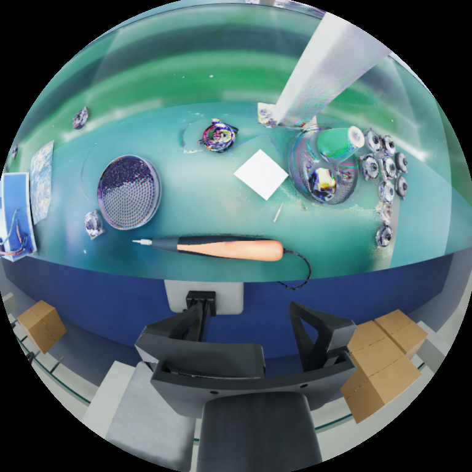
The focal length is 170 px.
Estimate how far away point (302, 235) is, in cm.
27.4
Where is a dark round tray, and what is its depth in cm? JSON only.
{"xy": [310, 155], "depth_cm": 22.9}
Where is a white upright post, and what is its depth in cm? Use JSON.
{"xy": [329, 79], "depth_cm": 9.1}
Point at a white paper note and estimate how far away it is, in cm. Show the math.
Location: (260, 179)
Endpoints: (246, 161), (277, 188)
Size in the image = sqrt((277 - 246)^2 + (188 - 161)^2) = 41 px
Real size ≈ 6.4 cm
Depth = focal length * real size / size in the image = 170 * 6.4 / 41 = 26.5 cm
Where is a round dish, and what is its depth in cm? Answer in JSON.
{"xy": [131, 192], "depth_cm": 23.8}
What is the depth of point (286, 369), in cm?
139.2
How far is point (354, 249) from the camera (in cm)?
28.4
